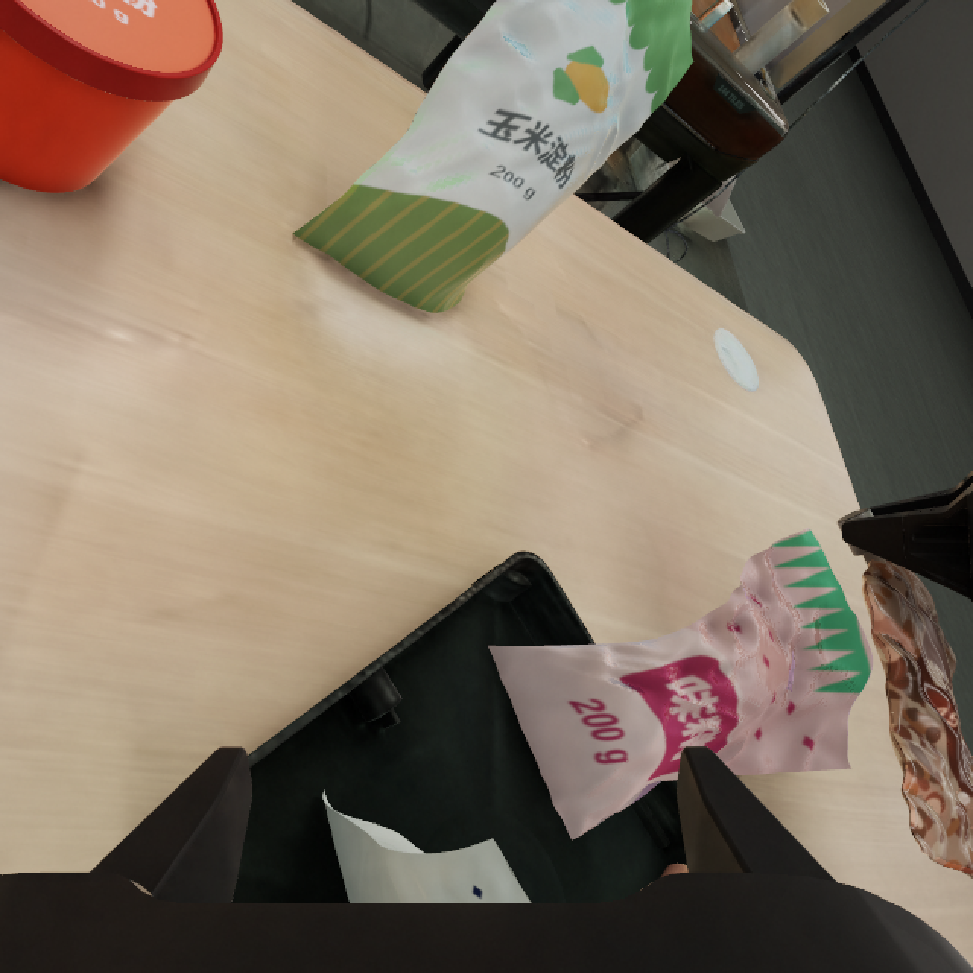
fingertips to the brown spotted packet at column 911, row 648 under 900 mm?
1. Yes 2. No
=> 1
In the direction the gripper is pointing, how far off is the point at column 376, row 447?
1. 373 mm 2. 735 mm 3. 189 mm
=> 1
Tell me the along-axis distance from the gripper's tips to the point at column 798, row 538.
1. 524 mm 2. 109 mm 3. 50 mm 4. 239 mm
=> 4
How far laterally do the gripper fingers have to travel to be aligned with the point at column 798, row 538?
1. right 142 mm 2. left 142 mm
=> 1
